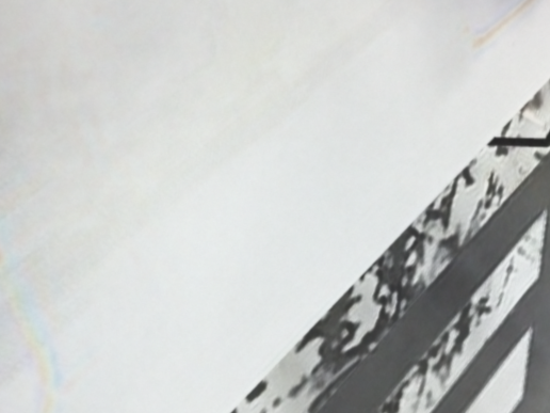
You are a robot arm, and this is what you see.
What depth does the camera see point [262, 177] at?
around 403 mm
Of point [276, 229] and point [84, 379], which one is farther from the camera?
point [276, 229]
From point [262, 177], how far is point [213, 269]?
around 52 mm
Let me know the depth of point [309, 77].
around 403 mm
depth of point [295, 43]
around 384 mm
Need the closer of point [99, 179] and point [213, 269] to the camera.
point [99, 179]
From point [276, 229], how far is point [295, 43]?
around 101 mm
